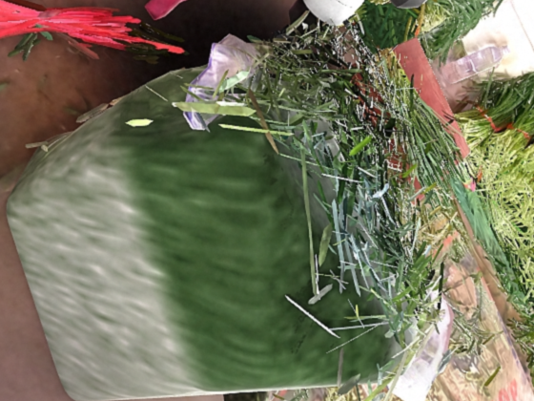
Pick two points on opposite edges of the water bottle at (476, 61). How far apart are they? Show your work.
True span ≈ 22.5 cm
Edge pixels: (444, 76), (502, 51)
Apparent span = √((502 - 444)² + (76 - 51)²) = 63 px
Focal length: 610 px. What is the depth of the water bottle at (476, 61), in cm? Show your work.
Depth = focal length × true span / apparent span = 610 × 22.5 / 63 = 217.9 cm
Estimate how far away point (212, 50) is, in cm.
73.9
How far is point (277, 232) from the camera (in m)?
0.650
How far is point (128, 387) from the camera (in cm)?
85.5
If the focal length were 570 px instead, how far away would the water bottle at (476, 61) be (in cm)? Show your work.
Depth = focal length × true span / apparent span = 570 × 22.5 / 63 = 203.6 cm
